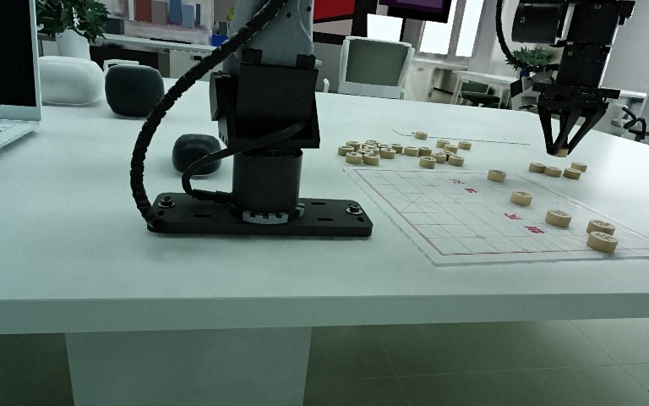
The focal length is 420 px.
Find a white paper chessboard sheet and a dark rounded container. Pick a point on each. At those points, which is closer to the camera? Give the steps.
White paper chessboard sheet: at (439, 212), depth ≈ 46.8 cm
Dark rounded container: at (140, 92), depth ≈ 72.2 cm
Compare the depths: 46.8 < 72.2
Closer: white paper chessboard sheet
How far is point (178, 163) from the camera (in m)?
0.489
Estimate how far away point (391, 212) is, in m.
0.452
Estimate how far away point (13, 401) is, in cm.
103.3
